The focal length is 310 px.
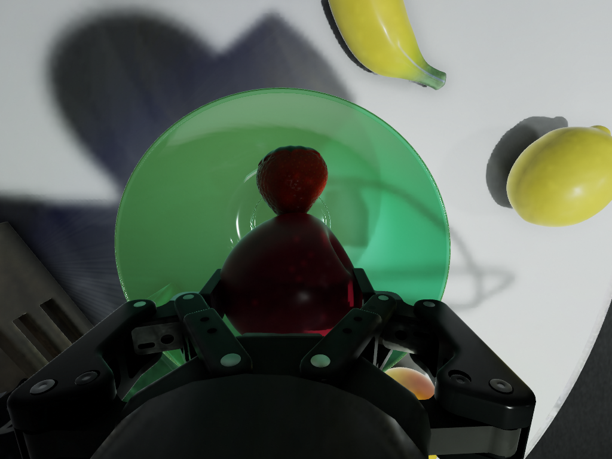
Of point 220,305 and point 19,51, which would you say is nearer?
point 220,305

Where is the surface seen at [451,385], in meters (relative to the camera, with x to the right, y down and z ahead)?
(0.040, 0.043, 0.084)

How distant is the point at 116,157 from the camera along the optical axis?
0.209 meters

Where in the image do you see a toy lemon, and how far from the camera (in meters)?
(550,176), 0.168 meters

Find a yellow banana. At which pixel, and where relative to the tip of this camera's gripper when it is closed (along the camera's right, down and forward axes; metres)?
(364, 27), offset (0.040, -0.137, -0.029)

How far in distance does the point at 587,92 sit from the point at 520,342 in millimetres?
186

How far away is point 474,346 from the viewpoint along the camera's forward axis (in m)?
0.101

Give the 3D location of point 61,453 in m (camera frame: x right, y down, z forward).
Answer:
(-0.066, 0.061, 0.083)

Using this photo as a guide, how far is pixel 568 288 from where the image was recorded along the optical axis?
233mm

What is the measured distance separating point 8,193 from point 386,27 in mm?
269

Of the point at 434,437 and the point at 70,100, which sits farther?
the point at 70,100

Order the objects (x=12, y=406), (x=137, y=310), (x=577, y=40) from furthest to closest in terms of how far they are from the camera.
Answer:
1. (x=577, y=40)
2. (x=137, y=310)
3. (x=12, y=406)

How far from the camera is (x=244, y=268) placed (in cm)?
14.9

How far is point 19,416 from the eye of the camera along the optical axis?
79 mm

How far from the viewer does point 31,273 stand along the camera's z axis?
0.712ft

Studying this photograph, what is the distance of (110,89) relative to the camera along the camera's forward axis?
19.8 centimetres

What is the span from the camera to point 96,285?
23.3 cm

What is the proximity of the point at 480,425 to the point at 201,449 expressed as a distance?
0.077m
